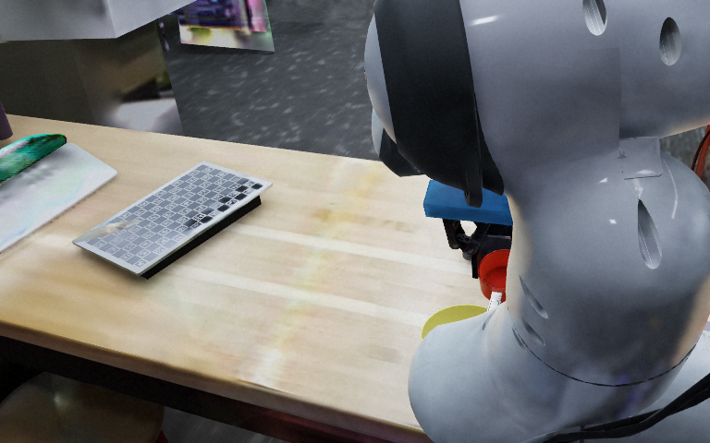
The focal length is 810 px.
depth of the white board at x=24, y=195
Use cm. Digits only.
157
Can you tell me which is farther away, the point at x=698, y=206 or the checkered board at x=152, y=229?
checkered board at x=152, y=229
depth from camera for the point at x=517, y=341
Use cm. Digits only.
47
Depth of the point at x=223, y=209 from the viewer (cm)? Digits only.
140
